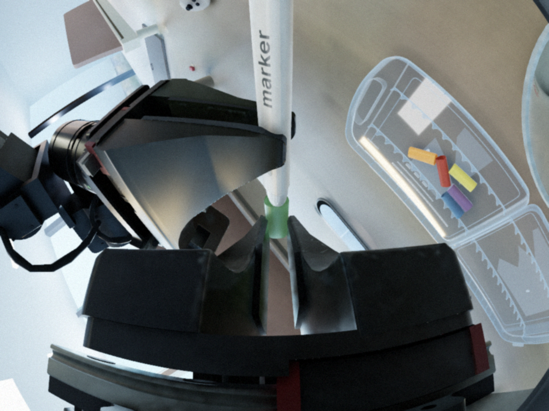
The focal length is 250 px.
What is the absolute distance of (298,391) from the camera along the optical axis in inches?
0.88

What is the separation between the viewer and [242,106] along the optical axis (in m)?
0.095

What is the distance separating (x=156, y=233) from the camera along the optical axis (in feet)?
0.459

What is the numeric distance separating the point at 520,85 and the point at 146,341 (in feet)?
0.849

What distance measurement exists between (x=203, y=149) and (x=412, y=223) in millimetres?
310

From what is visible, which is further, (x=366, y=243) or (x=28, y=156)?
(x=366, y=243)

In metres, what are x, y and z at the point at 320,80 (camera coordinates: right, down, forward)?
(0.062, -0.167, 0.294)

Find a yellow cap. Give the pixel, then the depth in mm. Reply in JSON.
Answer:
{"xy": [465, 179], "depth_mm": 193}

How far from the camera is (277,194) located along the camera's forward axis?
0.110 meters

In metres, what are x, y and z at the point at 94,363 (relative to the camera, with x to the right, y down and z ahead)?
(-0.029, 0.026, 0.027)

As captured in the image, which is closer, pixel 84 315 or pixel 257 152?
pixel 84 315

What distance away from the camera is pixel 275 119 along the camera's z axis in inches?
3.07

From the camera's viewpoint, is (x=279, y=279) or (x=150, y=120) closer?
(x=150, y=120)

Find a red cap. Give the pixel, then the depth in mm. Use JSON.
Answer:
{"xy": [440, 165], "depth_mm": 211}

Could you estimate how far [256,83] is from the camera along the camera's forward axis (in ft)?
0.236

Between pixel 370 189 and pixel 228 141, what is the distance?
0.977ft

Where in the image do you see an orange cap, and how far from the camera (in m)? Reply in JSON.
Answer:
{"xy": [422, 157], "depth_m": 0.225}

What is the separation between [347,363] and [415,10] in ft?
0.848

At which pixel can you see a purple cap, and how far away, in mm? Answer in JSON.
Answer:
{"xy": [458, 198], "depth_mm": 211}

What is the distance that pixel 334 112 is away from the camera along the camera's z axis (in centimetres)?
31.0

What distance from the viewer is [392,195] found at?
0.308 metres

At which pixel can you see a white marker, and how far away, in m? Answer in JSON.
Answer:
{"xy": [266, 42], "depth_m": 0.057}
